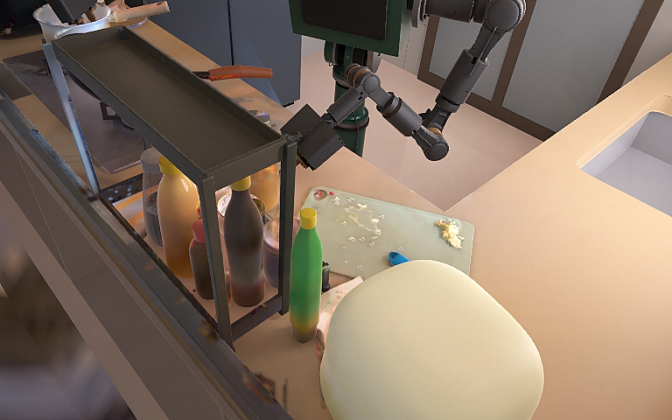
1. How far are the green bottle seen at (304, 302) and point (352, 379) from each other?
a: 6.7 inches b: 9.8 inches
a: 6.7 inches
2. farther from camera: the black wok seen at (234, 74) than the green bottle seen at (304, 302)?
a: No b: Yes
b: Yes
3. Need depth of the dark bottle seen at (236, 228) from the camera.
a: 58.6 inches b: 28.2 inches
b: 28.2 inches
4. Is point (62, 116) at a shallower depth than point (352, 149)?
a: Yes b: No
a: Yes
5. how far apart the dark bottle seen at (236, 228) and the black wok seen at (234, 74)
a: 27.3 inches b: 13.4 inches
a: 27.3 inches
